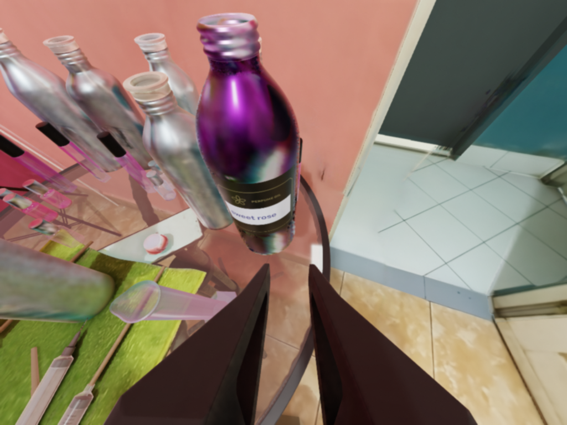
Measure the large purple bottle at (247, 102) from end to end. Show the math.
Actual size ~ 22.8 cm
Endpoints: (247, 13), (247, 247)
Size in pixels = 247 - 13 = 234 px
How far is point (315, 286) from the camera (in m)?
0.083
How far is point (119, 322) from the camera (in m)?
0.242
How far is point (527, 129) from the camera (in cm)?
116.3
